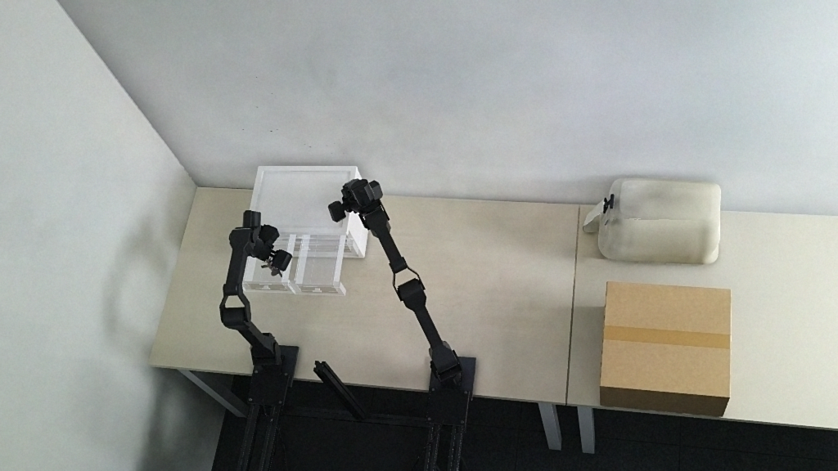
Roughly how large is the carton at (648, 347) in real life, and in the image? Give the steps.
Physical size ~ 35.9 cm
Endpoints: (602, 344), (730, 353)
Size in the image = sqrt((730 - 602)**2 + (353 - 344)**2) = 128 px
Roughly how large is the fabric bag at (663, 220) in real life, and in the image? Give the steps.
Physical size ~ 41.7 cm
Endpoints: (586, 216), (720, 223)
Size in the image = sqrt((720 - 586)**2 + (223 - 216)**2) = 134 px
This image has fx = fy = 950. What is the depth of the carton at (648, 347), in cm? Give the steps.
Distance from the camera = focal length * physical size / size in the image = 950 * 35.9 / 128 = 266.4 cm
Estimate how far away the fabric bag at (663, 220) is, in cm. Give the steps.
Distance from the camera = focal length * physical size / size in the image = 950 * 41.7 / 134 = 295.6 cm
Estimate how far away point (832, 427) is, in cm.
276.9
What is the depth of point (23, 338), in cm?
256.8
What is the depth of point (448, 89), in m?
2.728
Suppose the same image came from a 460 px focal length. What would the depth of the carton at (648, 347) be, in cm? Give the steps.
Distance from the camera = focal length * physical size / size in the image = 460 * 35.9 / 128 = 129.0 cm
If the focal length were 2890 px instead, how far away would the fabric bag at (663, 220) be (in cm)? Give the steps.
Distance from the camera = focal length * physical size / size in the image = 2890 * 41.7 / 134 = 899.4 cm
